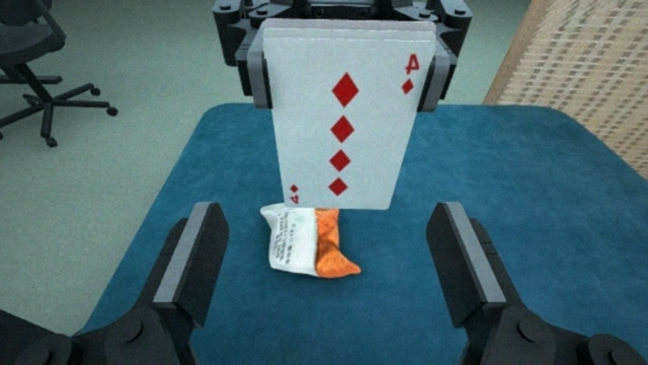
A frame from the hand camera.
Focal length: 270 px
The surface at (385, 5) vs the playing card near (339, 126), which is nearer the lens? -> Going with the playing card near (339, 126).
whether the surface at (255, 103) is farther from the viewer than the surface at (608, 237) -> nope
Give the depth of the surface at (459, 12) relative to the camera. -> About 0.124 m from the camera.
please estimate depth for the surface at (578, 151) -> Approximately 0.451 m.
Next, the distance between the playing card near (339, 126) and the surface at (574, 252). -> Looks like 0.371 m.
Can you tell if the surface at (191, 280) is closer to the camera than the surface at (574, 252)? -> yep
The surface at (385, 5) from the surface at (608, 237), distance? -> Approximately 0.408 m.
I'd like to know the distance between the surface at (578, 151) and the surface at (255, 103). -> About 0.568 m, straight-line.
